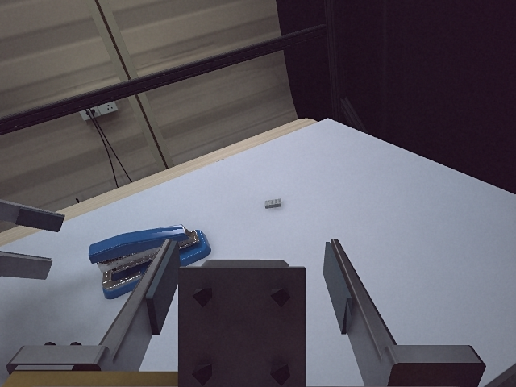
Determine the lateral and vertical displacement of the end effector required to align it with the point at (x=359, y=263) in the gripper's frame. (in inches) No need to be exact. Right by 4 inches, then down by 4 inches.
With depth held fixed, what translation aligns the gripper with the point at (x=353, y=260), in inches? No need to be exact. Right by 4 inches, then down by 4 inches.
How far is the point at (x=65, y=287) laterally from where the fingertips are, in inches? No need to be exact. Left by 10 inches.
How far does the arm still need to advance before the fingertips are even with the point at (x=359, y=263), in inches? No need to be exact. Roughly 5 inches.
